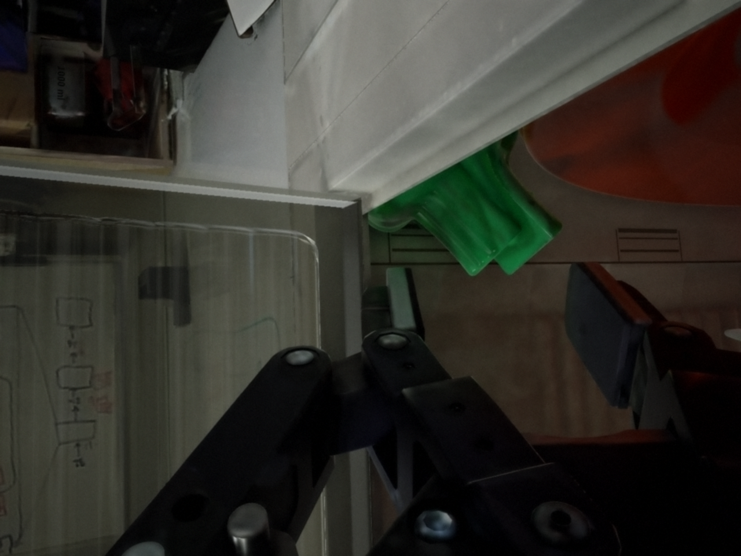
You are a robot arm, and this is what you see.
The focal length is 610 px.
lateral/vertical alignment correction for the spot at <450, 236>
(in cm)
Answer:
left 0.8, then up 1.3
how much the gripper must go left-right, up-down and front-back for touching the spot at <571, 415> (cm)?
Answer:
right 4.7, then down 6.8, then forward 3.8
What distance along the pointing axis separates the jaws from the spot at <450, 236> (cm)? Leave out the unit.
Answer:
1.4
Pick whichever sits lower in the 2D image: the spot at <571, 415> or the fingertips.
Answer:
the spot at <571, 415>
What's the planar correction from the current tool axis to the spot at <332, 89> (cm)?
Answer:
left 4.1, then up 5.5
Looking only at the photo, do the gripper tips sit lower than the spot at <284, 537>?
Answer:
no
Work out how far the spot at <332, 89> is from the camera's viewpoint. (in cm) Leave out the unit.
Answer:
15.3
